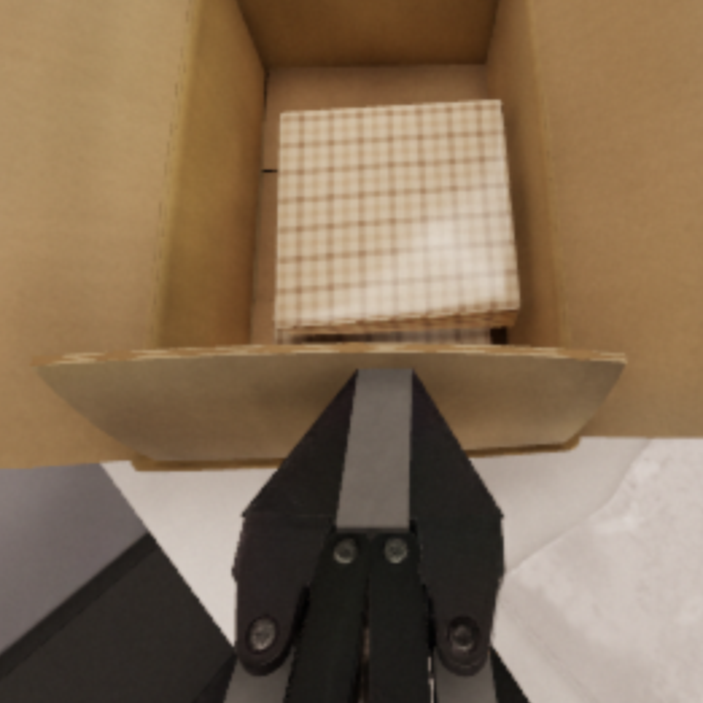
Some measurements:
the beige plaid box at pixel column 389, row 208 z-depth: 21.9 centimeters
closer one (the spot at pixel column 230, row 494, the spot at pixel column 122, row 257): the spot at pixel column 122, row 257
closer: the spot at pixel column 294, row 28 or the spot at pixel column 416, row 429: the spot at pixel column 416, row 429
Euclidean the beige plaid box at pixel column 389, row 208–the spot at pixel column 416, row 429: 13.7 centimeters
